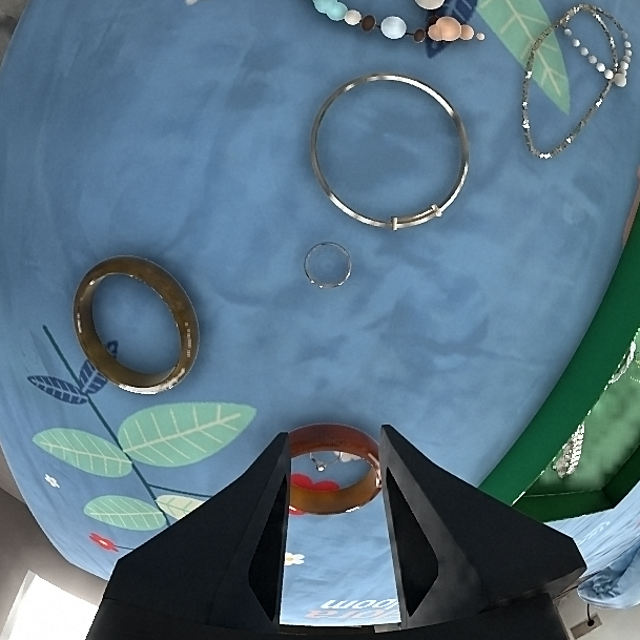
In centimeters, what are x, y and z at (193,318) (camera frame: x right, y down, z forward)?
(-5.8, 0.0, 14.4)

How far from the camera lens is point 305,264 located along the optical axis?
0.14 m

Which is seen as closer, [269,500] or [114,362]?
[269,500]

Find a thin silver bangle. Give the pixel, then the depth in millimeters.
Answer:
(408, 221), 132 millimeters

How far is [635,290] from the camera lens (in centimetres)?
12.5

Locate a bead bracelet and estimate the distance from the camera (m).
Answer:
[442, 25], 0.092 m

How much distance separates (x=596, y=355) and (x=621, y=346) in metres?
0.02

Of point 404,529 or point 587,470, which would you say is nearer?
point 404,529

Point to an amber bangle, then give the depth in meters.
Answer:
[306, 442], 0.162 meters

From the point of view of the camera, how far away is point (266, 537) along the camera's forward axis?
8.4 cm

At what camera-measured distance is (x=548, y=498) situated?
0.738 feet

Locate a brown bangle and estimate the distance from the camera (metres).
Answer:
(140, 379), 0.157 metres

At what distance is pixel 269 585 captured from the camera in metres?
0.07

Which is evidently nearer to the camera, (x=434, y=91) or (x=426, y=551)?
(x=426, y=551)

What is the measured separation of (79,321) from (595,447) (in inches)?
15.49

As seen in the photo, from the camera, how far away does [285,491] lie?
0.10 meters

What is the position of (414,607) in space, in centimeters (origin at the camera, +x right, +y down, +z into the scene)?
(2.6, 7.9, 6.3)

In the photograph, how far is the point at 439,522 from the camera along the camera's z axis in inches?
1.95

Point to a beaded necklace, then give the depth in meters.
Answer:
(597, 102), 0.102 meters

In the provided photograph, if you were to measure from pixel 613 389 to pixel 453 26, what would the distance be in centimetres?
26.1

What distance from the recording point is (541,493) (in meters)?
0.23

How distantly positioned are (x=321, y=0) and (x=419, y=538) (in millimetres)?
198
